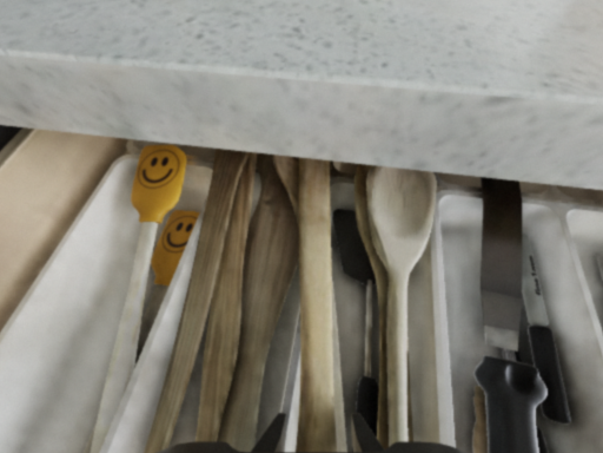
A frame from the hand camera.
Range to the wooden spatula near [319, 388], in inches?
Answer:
4.4 in
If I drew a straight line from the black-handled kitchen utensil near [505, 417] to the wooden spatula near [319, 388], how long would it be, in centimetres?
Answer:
11.3 cm
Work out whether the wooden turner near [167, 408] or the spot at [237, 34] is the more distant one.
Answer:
the wooden turner near [167, 408]
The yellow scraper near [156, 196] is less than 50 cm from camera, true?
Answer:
yes
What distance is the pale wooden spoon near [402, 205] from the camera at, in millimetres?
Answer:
157 mm
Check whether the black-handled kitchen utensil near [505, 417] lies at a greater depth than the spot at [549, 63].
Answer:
yes
